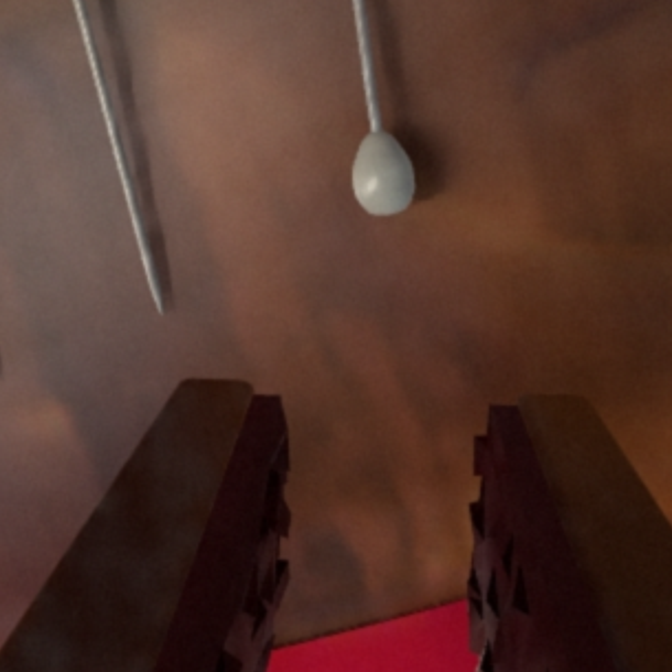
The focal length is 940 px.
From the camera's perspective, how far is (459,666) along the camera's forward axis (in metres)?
0.10

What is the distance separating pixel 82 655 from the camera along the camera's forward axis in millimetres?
39

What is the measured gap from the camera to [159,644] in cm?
4.0

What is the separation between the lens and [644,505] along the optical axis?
0.05 meters

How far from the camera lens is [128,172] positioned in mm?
93

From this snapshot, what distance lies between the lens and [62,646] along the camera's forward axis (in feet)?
0.13

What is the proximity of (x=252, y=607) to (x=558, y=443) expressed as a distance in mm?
22

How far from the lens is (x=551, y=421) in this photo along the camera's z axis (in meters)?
0.06

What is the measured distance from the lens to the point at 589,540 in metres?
0.05

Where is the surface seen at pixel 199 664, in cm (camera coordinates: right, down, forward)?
(-0.6, 1.3, 4.0)

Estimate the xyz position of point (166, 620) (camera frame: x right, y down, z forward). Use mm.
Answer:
(-7, 12, 42)

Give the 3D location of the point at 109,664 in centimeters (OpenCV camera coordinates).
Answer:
(-0.9, 1.3, 3.8)

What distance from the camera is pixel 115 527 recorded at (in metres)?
0.05
